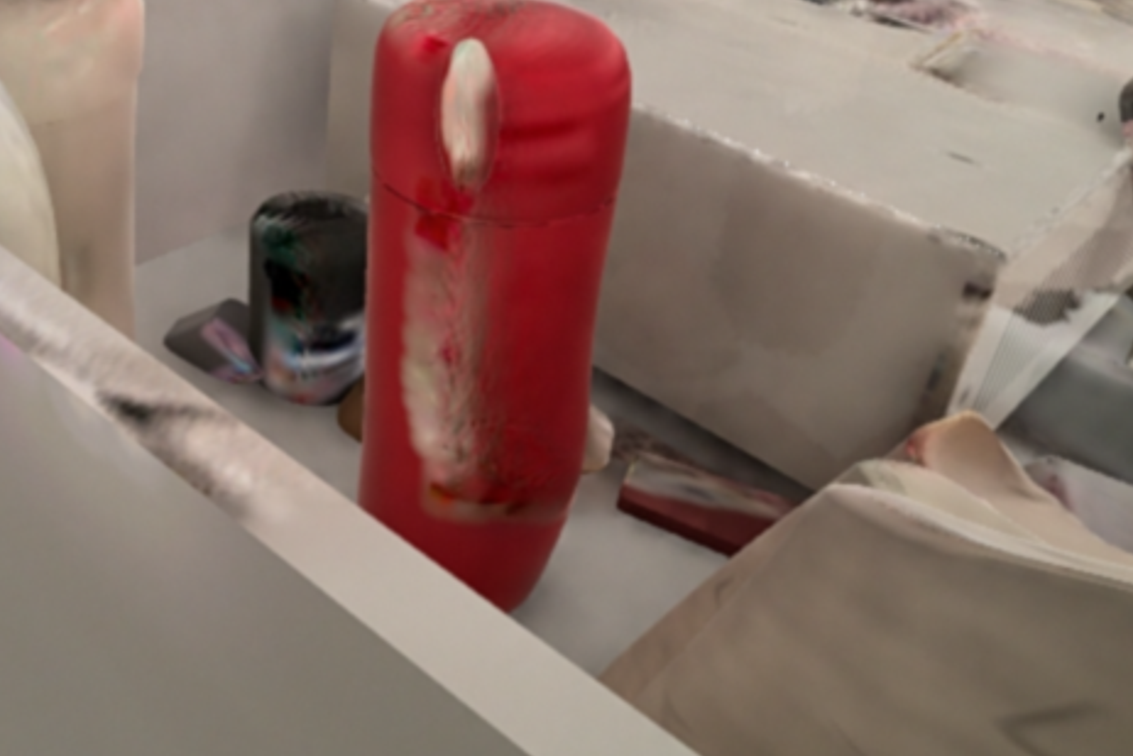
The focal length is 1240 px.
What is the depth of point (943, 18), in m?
0.518
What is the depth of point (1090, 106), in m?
0.448
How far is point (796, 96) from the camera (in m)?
0.429
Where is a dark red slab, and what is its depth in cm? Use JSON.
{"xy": [664, 495], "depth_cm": 41.8}
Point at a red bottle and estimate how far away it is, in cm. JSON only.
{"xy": [485, 448], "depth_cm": 32.6}
